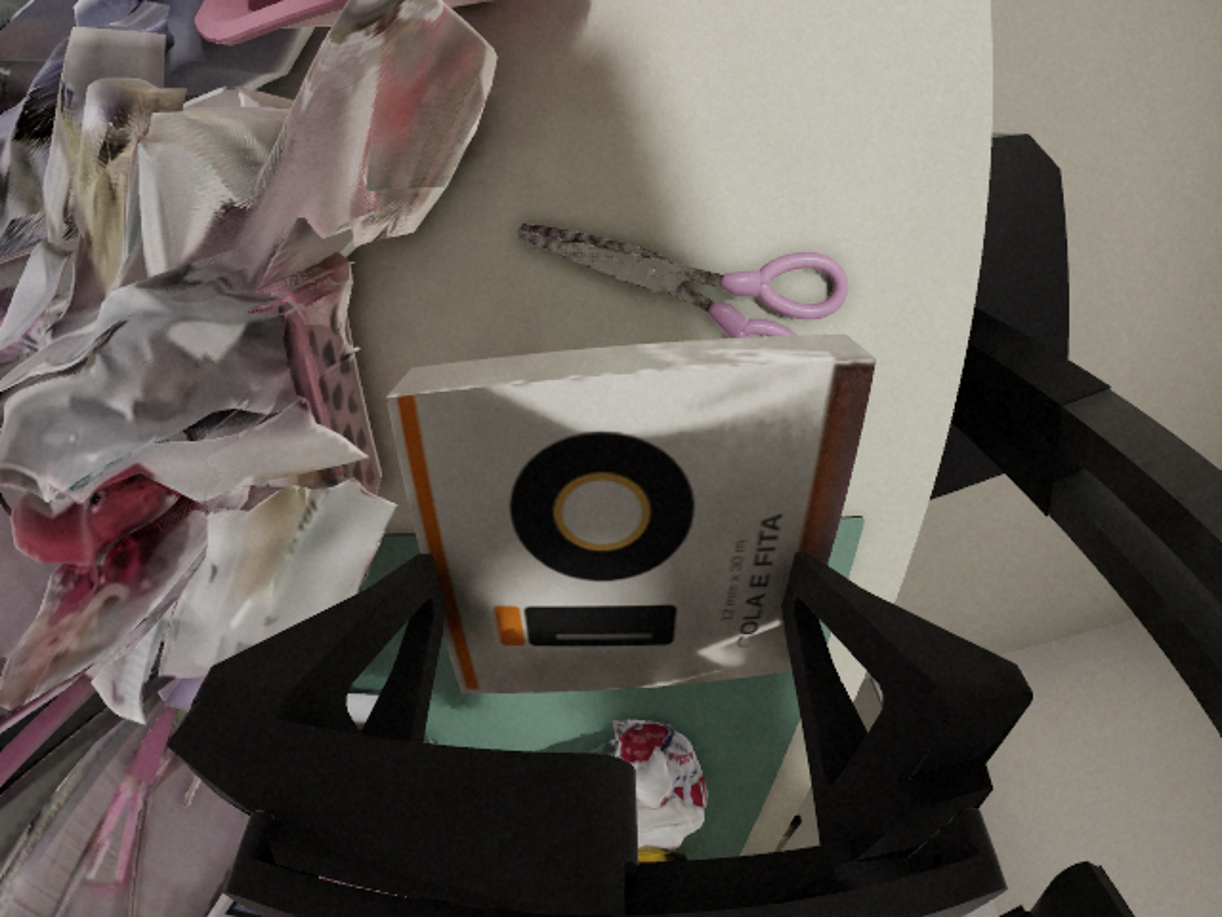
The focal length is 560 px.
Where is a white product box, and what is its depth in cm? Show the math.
Position in the image: (636, 564)
Edge pixels: (416, 534), (845, 499)
Span in pixels = √((845 − 416)² + (534 − 499)²) = 430 px
Real span ≈ 10.5 cm
Depth = focal length × real span ÷ span in pixels = 560 × 10.5 ÷ 430 = 13.7 cm
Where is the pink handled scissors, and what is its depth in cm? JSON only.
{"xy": [758, 281], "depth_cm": 22.8}
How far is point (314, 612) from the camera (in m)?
0.174
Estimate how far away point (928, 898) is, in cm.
4.3
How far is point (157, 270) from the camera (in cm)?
12.9
